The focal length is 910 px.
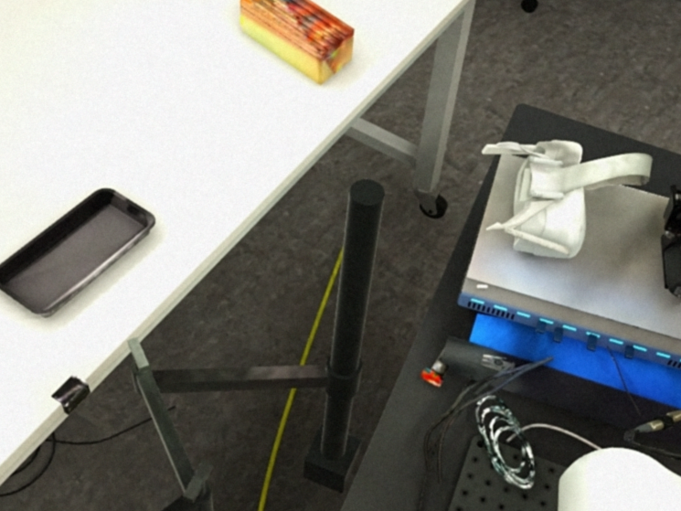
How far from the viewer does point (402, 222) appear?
99.19 inches

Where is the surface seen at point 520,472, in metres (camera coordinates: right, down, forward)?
(0.243, 0.292, 1.222)

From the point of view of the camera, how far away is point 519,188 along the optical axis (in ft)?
4.44

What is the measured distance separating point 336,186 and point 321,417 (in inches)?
28.95

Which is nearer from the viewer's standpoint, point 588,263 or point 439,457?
point 439,457

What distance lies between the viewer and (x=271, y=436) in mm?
2091

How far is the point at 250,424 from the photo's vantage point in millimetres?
2106

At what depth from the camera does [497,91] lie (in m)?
2.90

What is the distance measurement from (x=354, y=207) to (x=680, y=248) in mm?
630

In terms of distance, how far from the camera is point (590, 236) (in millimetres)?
1341

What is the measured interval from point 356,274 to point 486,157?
1873 millimetres

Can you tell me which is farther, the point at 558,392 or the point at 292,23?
the point at 292,23

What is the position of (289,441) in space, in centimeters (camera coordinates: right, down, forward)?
(-11.5, 42.3, 208.4)

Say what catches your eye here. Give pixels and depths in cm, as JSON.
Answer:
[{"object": "yellow block", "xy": [326, 69], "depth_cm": 166.2}, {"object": "black tray", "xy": [50, 251], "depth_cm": 139.7}]

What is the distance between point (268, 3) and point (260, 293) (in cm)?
85.3

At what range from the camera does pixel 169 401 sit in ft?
7.00

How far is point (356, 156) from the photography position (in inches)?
105.13

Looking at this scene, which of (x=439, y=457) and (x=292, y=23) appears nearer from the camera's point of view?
(x=439, y=457)
